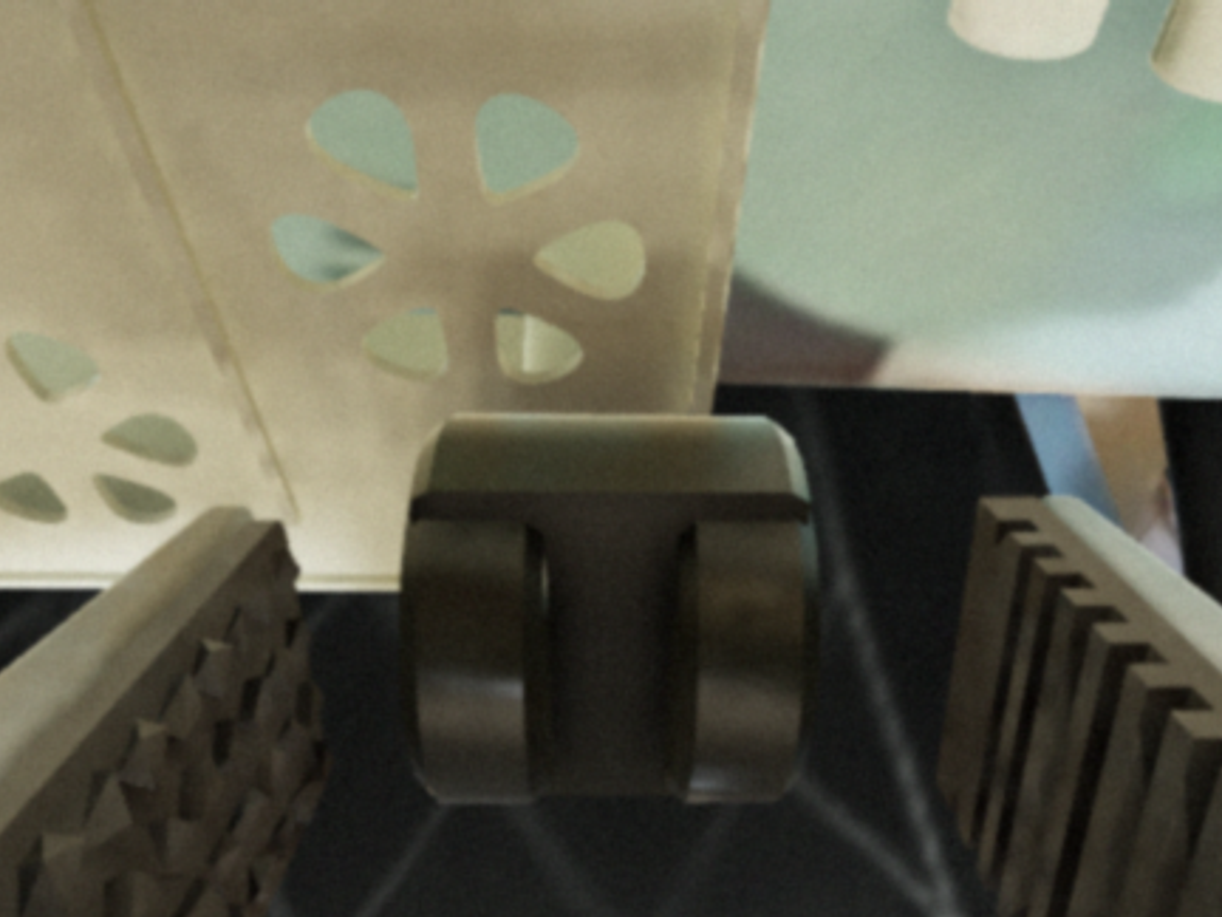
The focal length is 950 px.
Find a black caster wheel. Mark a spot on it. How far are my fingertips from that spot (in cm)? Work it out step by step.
Where the fingertips would meet: pixel (643, 650), depth ≈ 7.1 cm
Black caster wheel: pixel (572, 539), depth ≈ 6.5 cm
Forward = object depth - fingertip depth = 6.5 - 7.1 = -0.6 cm
Right of the fingertips ≈ -0.5 cm
Down from the fingertips ≈ -0.8 cm
Total distance = √(forward² + right² + down²) = √((-0.6)² + (-0.5)² + (-0.8)²) = 1.1 cm
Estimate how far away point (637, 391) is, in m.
0.088
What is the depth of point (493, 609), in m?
0.061
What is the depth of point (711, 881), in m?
0.221
